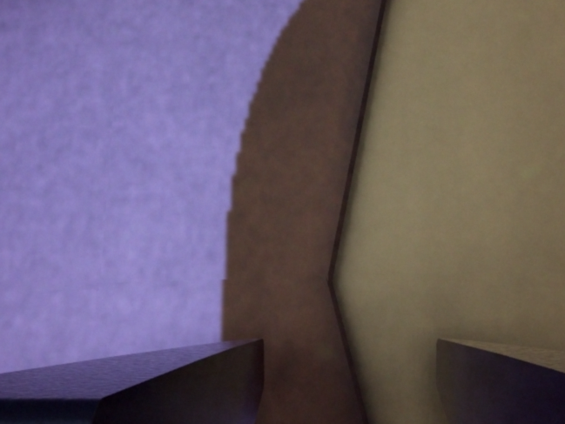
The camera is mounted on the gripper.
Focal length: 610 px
Quick one: lateral offset from the jaws to the point at [313, 120] in mm?
Left 8 millimetres.
For alignment with the point at [179, 252], is a left correction of the hand required?
[a] No [b] Yes
b
Compute the distance along the gripper's forward axis from the finger tips to the point at [179, 252].
[a] 25 millimetres [b] 15 millimetres
b
Along the hand's up/down axis, how far is the point at [313, 120] from the gripper's pointing line?
[a] up 50 millimetres [b] down 50 millimetres
a
